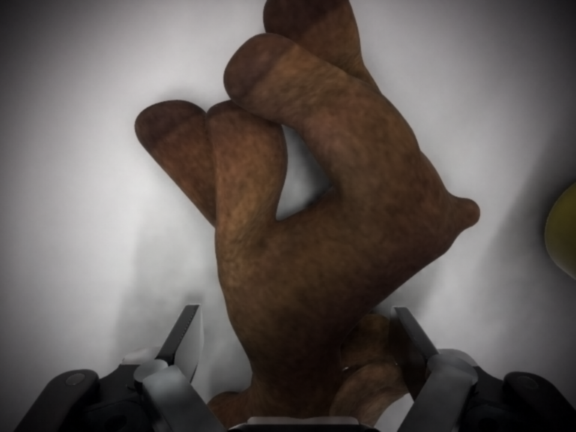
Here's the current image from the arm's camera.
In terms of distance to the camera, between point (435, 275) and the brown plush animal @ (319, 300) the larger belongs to point (435, 275).
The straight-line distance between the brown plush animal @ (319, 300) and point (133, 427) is 0.071 metres.
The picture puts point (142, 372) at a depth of 0.101 metres.
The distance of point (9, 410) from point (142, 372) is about 0.170 metres.
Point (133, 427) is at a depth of 0.101 metres.
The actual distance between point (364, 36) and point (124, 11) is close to 0.102 metres.
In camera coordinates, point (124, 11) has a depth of 0.137 metres.
